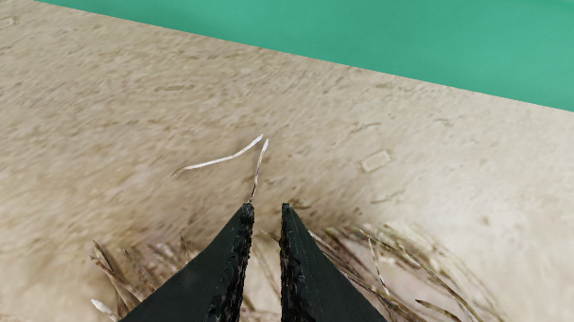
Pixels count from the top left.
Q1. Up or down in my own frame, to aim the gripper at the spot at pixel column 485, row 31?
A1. up

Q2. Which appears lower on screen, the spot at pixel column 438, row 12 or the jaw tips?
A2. the jaw tips

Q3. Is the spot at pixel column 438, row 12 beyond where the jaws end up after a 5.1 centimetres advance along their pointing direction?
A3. yes

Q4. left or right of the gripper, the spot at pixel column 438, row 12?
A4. right

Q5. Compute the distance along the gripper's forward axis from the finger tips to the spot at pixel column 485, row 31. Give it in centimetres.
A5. 8.6 centimetres

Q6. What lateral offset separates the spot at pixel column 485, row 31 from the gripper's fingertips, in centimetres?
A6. 14.8 centimetres right

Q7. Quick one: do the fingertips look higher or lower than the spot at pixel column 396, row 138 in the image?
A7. lower

